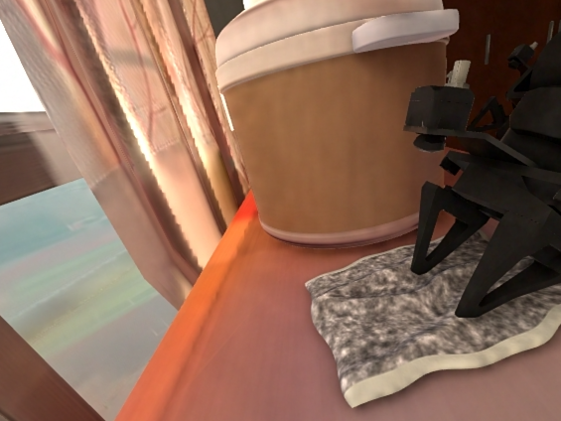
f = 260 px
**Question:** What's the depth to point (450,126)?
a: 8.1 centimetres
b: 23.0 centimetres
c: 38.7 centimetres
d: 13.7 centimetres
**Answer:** d

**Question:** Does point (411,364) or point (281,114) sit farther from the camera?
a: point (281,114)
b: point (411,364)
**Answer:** a

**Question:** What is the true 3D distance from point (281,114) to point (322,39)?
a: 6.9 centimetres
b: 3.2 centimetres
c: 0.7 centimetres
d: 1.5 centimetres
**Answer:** a

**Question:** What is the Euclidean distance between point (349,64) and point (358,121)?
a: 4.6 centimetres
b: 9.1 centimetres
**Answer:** a

